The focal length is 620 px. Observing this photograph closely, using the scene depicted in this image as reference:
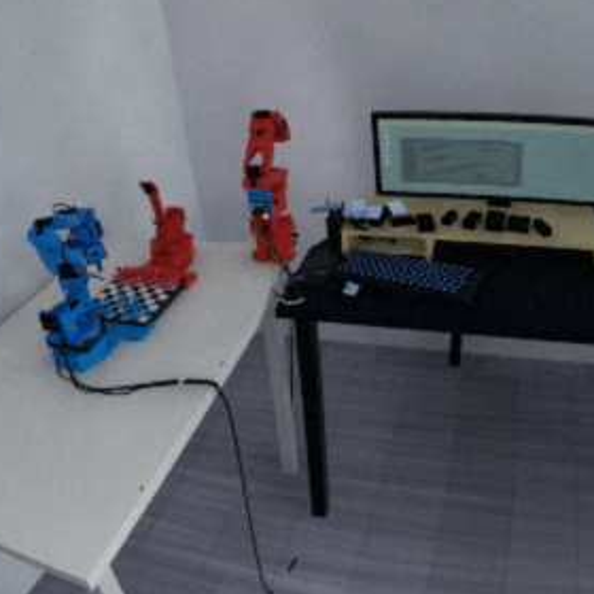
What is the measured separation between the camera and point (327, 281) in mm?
1388

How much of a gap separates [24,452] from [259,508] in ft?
3.045

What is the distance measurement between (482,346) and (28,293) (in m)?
1.599

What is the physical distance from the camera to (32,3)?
4.302ft

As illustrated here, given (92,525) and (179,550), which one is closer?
(92,525)

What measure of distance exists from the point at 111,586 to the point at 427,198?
3.847 ft

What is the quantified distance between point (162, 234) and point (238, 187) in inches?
31.21

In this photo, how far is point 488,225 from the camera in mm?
1366

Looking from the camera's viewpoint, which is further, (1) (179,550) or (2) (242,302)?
(1) (179,550)

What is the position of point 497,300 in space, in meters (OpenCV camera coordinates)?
(0.422, 0.007, 1.256)

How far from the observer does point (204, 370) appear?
1125 mm

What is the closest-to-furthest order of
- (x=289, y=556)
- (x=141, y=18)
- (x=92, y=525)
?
(x=92, y=525) < (x=289, y=556) < (x=141, y=18)

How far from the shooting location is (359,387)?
2.174 m

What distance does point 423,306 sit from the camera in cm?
126.3

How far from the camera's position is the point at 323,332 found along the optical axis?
2424 millimetres

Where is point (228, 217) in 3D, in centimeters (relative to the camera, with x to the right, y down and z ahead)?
(-25.4, -29.5, 227.0)

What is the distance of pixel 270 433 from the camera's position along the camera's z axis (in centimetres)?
200.8

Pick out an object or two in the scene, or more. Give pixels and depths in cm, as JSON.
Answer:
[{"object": "monitor", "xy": [410, 149], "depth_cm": 144.2}, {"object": "keyboard", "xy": [446, 289], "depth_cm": 126.7}, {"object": "chess board", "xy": [143, 295], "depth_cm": 134.5}]
